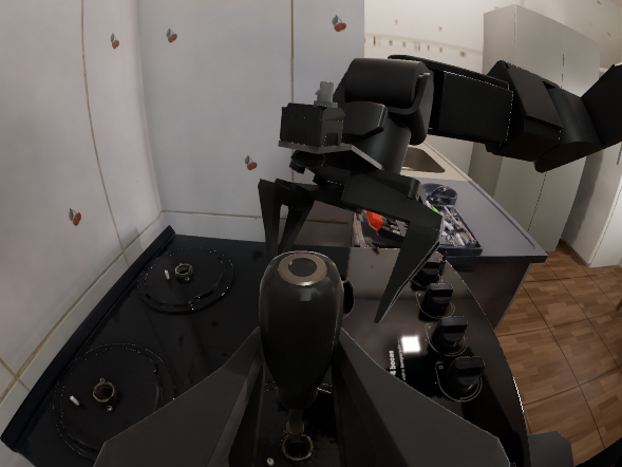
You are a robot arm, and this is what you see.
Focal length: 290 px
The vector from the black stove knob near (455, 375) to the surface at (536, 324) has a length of 167.3 centimeters.
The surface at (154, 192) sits 59.9 centimeters from the camera.
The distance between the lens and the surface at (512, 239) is 64.0 centimeters.
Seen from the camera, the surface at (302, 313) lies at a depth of 7.1 centimeters.
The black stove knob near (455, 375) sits 26.3 centimeters from the camera.
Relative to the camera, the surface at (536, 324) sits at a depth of 131.5 centimeters.
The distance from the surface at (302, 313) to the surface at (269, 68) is 52.3 centimeters.
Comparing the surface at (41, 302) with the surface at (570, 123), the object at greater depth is the surface at (41, 302).
